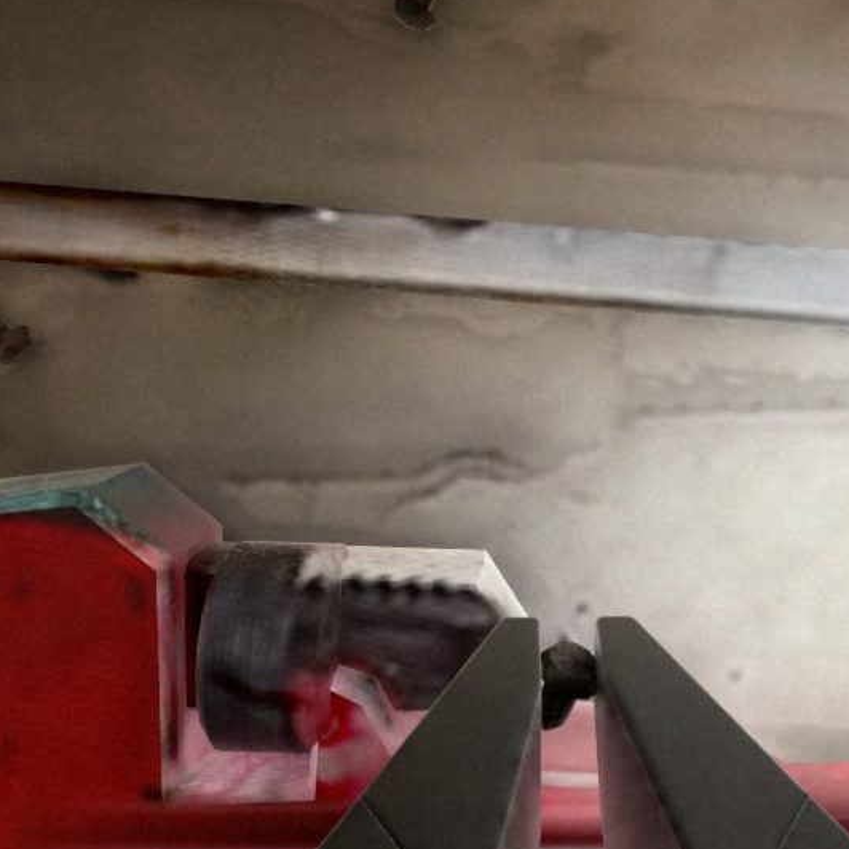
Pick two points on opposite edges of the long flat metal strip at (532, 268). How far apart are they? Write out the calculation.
Physical span ≈ 1.2 cm
Edges: (529, 302), (536, 225)
Span in the image = √((536 − 529)² + (302 − 225)²) = 77 px
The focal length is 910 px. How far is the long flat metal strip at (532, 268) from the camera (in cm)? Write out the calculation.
Distance from the camera = focal length × physical span / span in the image = 910 × 1.2 / 77 = 14.2 cm
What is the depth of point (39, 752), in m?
0.121
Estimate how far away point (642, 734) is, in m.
0.073
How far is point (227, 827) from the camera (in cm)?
12.2
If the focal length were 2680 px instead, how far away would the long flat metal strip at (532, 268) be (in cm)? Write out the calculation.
Distance from the camera = focal length × physical span / span in the image = 2680 × 1.2 / 77 = 41.8 cm
